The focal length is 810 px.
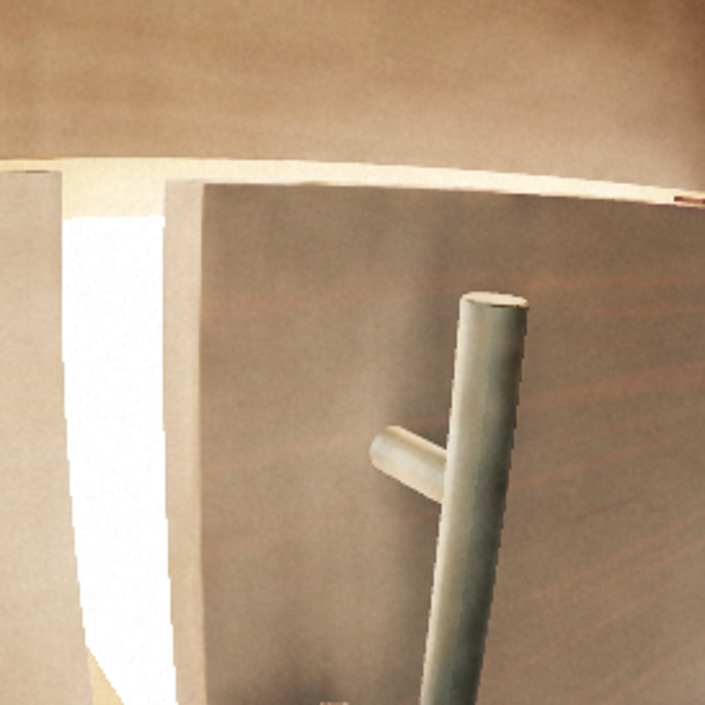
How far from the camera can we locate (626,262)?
204 millimetres

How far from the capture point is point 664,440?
0.237 metres

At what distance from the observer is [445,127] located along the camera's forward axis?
10.37 inches

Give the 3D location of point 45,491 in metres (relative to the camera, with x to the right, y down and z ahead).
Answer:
(-0.085, 0.038, 0.212)

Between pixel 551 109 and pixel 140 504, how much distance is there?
0.329 meters

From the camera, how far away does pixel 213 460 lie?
14.7cm

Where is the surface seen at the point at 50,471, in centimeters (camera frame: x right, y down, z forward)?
(-8.3, 3.3, 21.2)

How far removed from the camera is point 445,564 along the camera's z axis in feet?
0.489

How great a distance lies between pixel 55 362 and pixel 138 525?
263 millimetres

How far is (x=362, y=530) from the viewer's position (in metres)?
0.172

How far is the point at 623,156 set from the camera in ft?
1.052

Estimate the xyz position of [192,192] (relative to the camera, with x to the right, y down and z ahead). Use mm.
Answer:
(-28, -28, 137)

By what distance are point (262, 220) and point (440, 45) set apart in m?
0.145

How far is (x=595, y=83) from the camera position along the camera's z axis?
301 mm

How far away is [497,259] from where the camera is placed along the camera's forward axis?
0.177 meters
